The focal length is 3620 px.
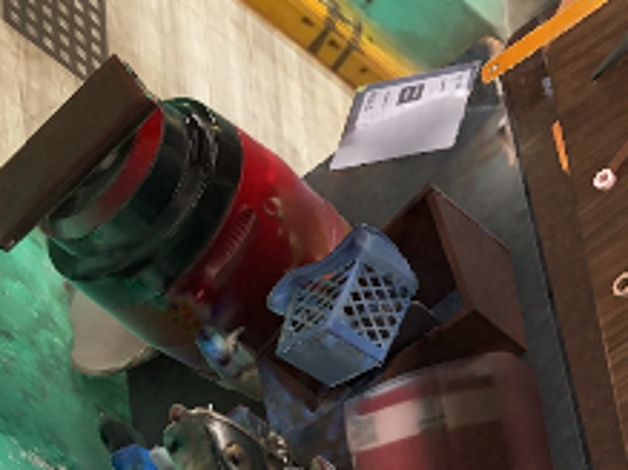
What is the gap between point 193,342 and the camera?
3.11 metres

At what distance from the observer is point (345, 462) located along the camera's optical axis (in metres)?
3.04

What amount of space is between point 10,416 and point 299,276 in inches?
14.21

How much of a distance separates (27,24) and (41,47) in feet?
0.10

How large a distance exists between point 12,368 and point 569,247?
0.56 metres

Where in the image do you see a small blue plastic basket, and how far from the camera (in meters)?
(348, 362), 2.896 meters

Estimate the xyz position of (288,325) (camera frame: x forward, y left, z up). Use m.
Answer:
(2.942, 0.021, -0.073)

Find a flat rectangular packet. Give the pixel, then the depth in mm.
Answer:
(391, 110), 3282 mm

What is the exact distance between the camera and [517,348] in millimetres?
2969

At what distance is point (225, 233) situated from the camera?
3.05 meters

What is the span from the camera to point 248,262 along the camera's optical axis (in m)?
3.07

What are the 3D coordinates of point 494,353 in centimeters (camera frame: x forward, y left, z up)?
(292.8, -14.6, -9.6)

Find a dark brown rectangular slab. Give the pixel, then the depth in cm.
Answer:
(24, 207), 307.3 cm

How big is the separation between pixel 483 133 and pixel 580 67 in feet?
0.97

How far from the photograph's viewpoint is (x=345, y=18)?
4536 mm

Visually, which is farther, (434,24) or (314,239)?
(434,24)

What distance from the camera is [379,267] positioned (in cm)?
295.6

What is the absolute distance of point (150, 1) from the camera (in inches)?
167.22
